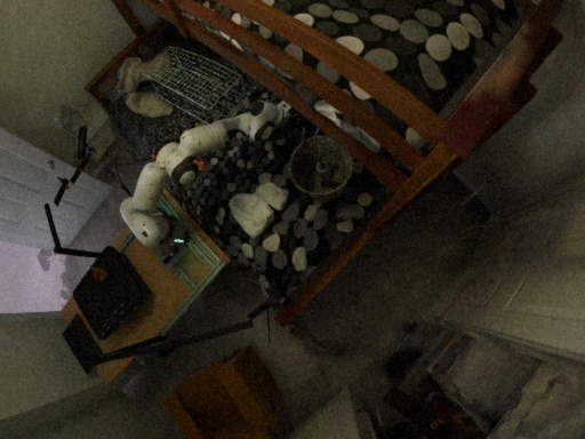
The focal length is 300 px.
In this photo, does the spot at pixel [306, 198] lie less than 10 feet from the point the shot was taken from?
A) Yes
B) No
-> A)
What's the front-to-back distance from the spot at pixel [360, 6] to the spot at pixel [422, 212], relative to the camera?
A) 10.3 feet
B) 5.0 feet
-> B)
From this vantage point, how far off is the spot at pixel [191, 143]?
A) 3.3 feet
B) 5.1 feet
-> A)
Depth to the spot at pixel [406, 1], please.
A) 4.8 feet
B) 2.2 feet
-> B)
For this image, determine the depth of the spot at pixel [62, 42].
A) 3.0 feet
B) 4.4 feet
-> B)
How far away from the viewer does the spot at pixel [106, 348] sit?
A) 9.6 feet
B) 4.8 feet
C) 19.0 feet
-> B)
